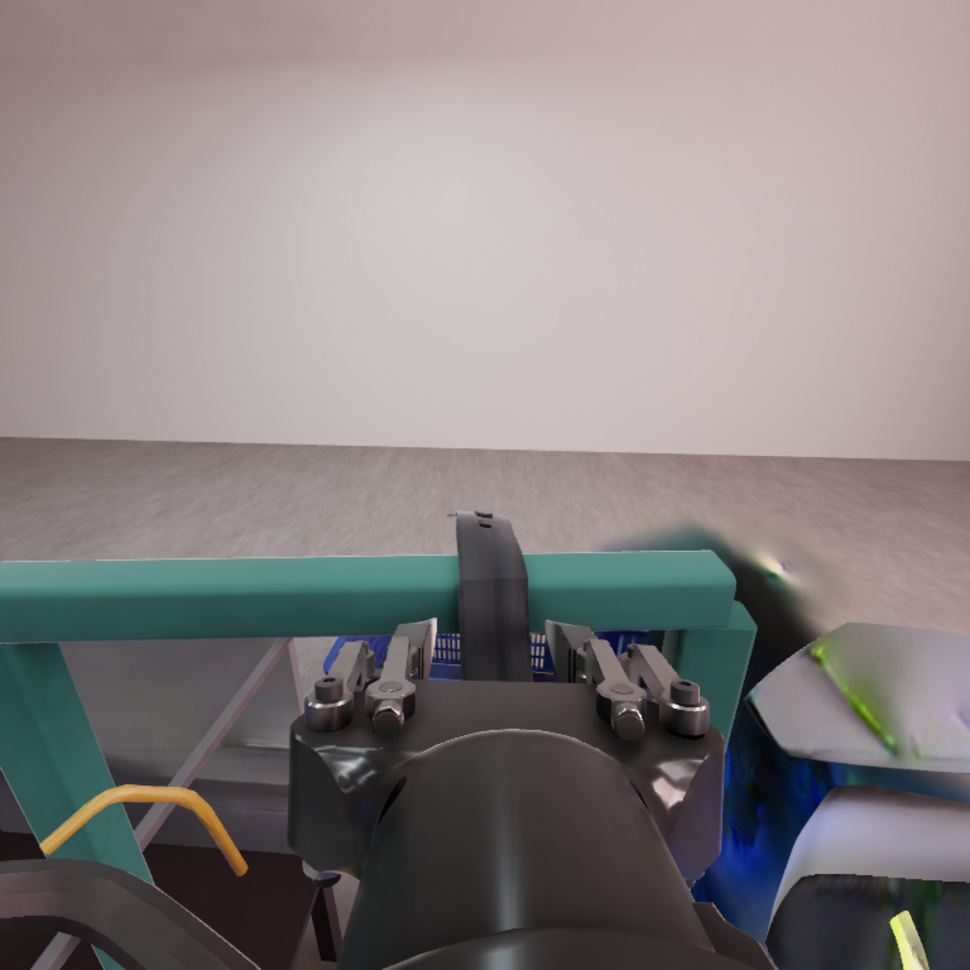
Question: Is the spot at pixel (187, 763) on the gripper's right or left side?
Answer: Left.

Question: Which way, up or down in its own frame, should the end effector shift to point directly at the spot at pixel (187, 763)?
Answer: The gripper should go down.

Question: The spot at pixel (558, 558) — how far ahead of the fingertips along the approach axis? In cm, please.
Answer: Something like 2.4 cm.

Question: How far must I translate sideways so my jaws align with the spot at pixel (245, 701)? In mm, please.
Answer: Approximately 252 mm to the left.

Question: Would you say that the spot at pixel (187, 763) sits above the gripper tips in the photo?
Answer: No.

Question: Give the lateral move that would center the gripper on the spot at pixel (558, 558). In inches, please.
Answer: Just about 1.3 in to the right.

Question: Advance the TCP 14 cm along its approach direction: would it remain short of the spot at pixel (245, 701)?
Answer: yes

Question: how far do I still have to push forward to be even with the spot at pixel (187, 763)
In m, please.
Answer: 0.242 m from the fingertips.

